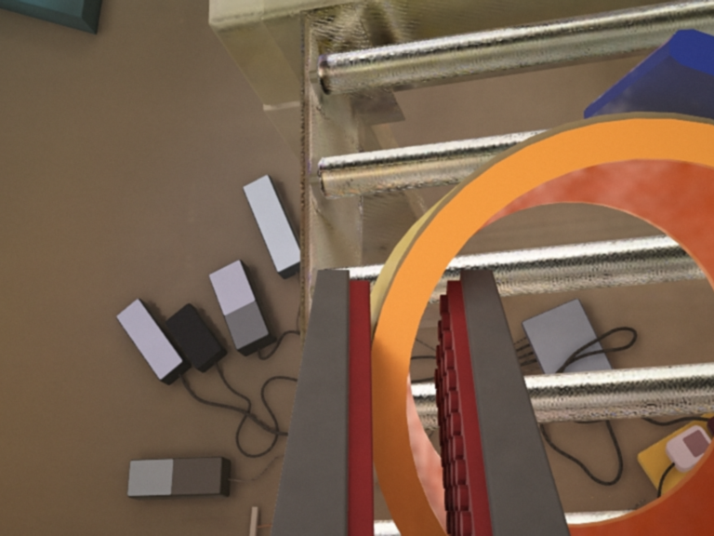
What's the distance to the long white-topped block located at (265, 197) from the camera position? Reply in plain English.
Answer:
Its depth is about 135.4 centimeters.
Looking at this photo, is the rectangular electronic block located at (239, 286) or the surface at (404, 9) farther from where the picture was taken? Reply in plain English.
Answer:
The rectangular electronic block located at (239, 286) is more distant.
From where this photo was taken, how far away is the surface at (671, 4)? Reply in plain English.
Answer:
56.4 centimeters, roughly.
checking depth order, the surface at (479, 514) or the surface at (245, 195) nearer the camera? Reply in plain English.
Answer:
Should be the surface at (479, 514).
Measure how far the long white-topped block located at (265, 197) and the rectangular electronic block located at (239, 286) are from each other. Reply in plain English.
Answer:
That's roughly 12.8 centimeters.
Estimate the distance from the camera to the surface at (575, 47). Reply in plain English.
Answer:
Depth: 57.4 centimeters.
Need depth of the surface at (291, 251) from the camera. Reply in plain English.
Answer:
Roughly 131.7 centimeters from the viewpoint.
